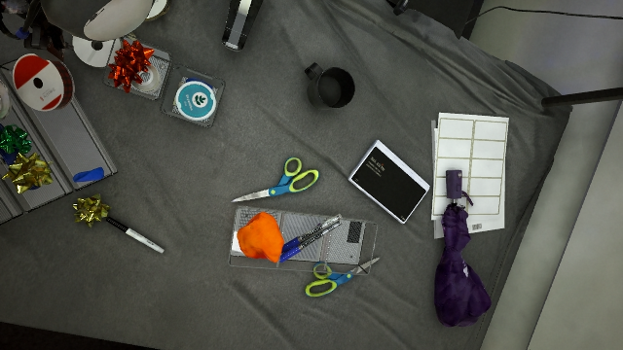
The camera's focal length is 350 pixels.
Tell me the distance from the viewpoint to the surface at x=298, y=290. (in mm) Just the number.
Answer: 860
Need depth of the orange cloth at x=261, y=245 from the camera. (in mm) Just the number.
Answer: 760
Checking: how far is the black white box at x=390, y=192 from my camera right now (mm)? Just the number.
Answer: 878
At what distance from the camera does the white label sheets at x=463, y=138 appear (mm)? Just the number.
Answer: 930
